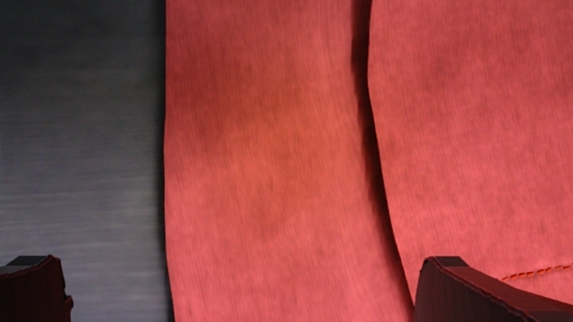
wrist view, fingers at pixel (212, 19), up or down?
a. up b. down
a
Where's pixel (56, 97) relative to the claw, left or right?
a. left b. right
a
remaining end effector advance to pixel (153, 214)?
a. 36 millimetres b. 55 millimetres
b
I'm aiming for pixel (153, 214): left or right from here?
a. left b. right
a
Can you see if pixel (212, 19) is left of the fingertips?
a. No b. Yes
b
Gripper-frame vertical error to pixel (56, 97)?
Up by 19 millimetres.
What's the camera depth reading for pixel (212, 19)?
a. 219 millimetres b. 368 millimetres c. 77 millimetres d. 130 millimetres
d
